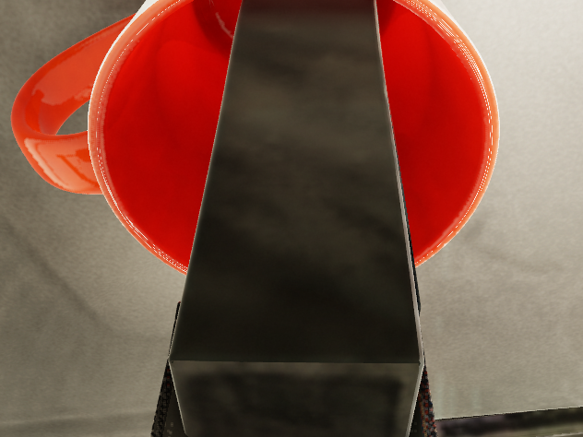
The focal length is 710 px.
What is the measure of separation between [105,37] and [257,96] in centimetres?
12.6

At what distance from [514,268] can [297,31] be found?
0.230m

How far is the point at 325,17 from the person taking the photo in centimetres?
13.9

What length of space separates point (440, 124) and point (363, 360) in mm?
120

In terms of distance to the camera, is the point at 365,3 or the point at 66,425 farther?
the point at 66,425

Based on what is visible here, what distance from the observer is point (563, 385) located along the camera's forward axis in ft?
1.276

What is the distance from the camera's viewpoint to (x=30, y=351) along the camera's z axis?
370mm

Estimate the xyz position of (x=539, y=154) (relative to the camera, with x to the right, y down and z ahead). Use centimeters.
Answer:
(10.2, -2.6, 29.1)

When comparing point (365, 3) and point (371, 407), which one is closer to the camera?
point (371, 407)

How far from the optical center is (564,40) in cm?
25.9

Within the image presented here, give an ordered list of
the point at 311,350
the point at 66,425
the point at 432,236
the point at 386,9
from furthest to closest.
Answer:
the point at 66,425 > the point at 386,9 > the point at 432,236 > the point at 311,350

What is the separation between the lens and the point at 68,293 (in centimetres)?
34.3

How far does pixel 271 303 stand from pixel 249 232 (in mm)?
13

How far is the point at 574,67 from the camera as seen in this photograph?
26.6 centimetres

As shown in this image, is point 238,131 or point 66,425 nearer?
point 238,131

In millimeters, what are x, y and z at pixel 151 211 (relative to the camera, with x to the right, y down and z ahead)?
(-34, -2, 177)

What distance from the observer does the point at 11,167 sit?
29.6 centimetres

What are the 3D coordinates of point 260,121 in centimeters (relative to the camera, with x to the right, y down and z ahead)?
(-0.5, -1.5, 11.2)

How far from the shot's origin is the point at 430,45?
19.0cm

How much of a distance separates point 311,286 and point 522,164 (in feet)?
0.764

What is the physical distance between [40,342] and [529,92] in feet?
0.862

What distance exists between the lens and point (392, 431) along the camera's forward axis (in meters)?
0.081

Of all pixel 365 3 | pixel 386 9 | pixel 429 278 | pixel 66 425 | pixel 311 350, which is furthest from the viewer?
pixel 66 425
